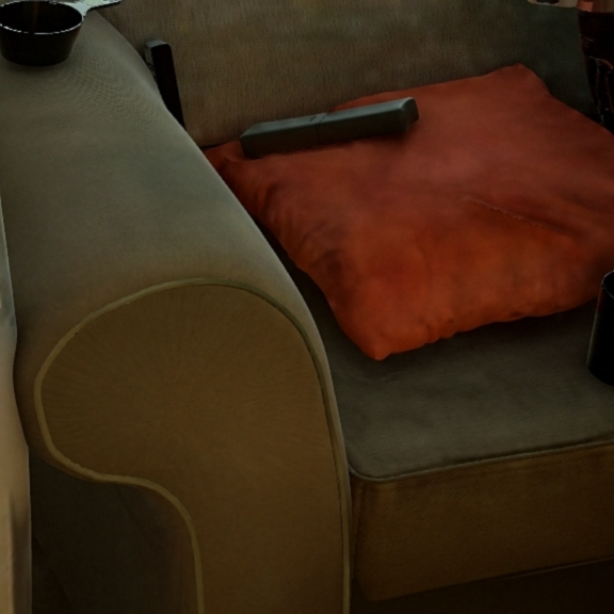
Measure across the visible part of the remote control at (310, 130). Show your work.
True span ≈ 19.3 cm
Edge pixels: (239, 143), (418, 113)
Span in pixels = √((418 − 239)² + (143 − 113)²) = 181 px
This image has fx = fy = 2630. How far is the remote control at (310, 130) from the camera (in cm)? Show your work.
Distance from the camera = focal length × true span / span in pixels = 2630 × 19.3 / 181 = 280.4 cm
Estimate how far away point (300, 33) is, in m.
2.822
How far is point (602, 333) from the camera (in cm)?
254.6
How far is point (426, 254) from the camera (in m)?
2.557
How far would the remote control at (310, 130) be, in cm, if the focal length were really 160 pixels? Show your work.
Distance from the camera = focal length × true span / span in pixels = 160 × 19.3 / 181 = 17.1 cm
